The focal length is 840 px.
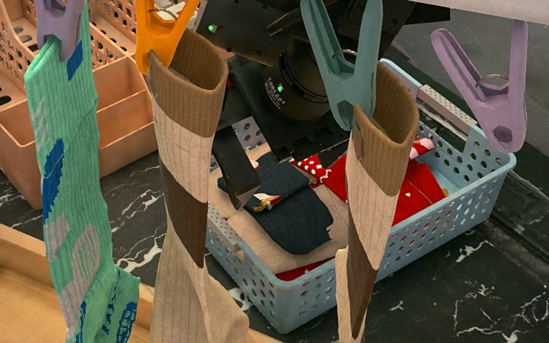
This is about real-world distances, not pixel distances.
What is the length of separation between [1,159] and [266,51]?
448 mm

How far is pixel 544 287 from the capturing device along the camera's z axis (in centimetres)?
81.9

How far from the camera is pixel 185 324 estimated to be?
0.558 meters

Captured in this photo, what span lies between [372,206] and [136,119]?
1.990 ft

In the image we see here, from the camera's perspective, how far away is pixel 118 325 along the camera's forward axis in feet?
1.986

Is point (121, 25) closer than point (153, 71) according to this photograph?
No

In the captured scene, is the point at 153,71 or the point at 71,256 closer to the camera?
the point at 153,71

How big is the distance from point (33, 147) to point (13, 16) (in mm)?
359

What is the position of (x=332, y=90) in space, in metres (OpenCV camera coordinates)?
(0.024, -0.034, 0.352)

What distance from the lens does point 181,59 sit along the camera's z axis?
16.44 inches

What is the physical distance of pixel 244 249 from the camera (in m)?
0.734

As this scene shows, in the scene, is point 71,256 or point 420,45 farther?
point 420,45

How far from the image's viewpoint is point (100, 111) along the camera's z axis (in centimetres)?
89.7

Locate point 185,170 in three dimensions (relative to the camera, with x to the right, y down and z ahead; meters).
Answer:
(-0.044, -0.001, 0.420)

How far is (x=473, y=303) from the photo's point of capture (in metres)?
0.803

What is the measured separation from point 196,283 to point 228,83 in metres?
0.219

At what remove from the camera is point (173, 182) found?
444 mm
